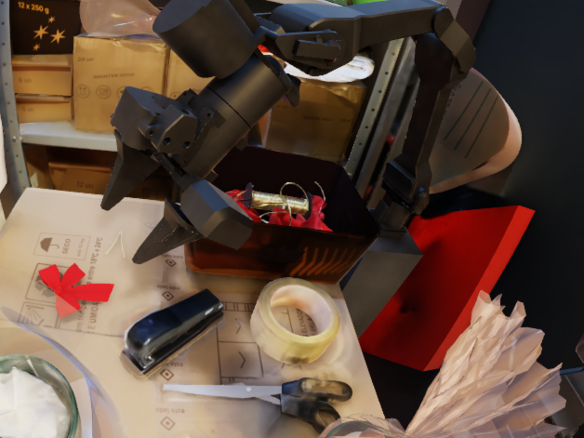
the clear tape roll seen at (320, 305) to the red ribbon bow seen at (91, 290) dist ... 11 inches.
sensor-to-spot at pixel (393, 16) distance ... 12 inches.
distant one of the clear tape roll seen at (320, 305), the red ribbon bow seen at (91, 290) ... The clear tape roll.
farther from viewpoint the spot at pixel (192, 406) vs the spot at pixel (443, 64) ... The spot at pixel (443, 64).
